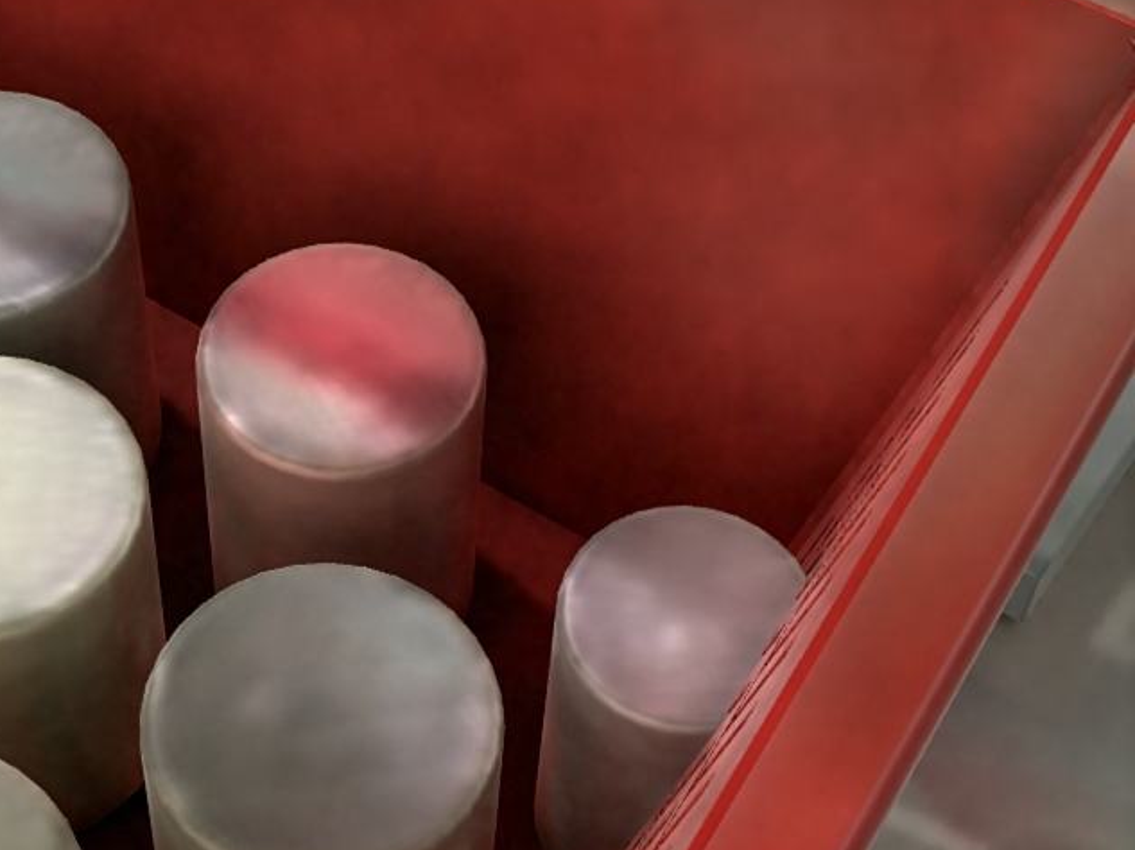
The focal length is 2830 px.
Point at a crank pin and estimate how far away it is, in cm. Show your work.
Position in the image: (296, 768)
Edges: (141, 757), (502, 757)
Apparent size = 502 - 141 = 361 px
Physical size ~ 5.5 cm
Depth = focal length * physical size / apparent size = 2830 * 5.5 / 361 = 43.1 cm
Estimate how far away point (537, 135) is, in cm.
49.6
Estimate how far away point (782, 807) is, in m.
0.35
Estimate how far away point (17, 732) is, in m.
0.47
